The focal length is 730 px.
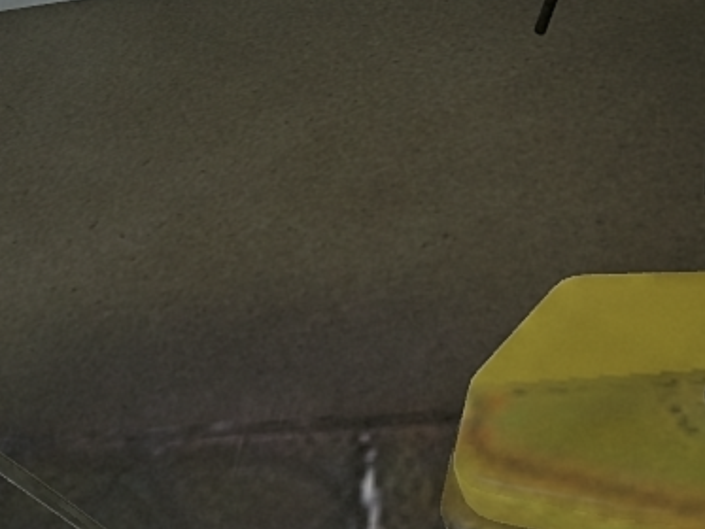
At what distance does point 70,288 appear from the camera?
86.0 centimetres

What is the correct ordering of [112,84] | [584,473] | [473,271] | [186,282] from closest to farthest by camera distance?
[584,473] → [473,271] → [186,282] → [112,84]

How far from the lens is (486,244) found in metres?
0.74

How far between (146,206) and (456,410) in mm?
515

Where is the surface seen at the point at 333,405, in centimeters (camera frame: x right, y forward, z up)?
(-1.5, 64.2, -12.3)

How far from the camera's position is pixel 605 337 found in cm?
52.2

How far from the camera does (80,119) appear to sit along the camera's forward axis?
1.16 metres

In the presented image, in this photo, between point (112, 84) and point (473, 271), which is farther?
point (112, 84)

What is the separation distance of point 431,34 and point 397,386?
0.64 m

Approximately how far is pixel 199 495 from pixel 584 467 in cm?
32.0

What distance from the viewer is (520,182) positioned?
79.4cm

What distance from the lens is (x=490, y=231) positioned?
749 mm

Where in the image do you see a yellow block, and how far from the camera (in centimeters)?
[588,422], 47.6 centimeters

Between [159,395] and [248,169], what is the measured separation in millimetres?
346

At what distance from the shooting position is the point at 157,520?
1.988 ft

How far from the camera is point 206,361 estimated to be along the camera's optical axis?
72.0 centimetres

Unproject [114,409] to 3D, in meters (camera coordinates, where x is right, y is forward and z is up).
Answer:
(-0.218, 0.708, -0.135)

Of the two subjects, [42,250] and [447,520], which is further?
[42,250]
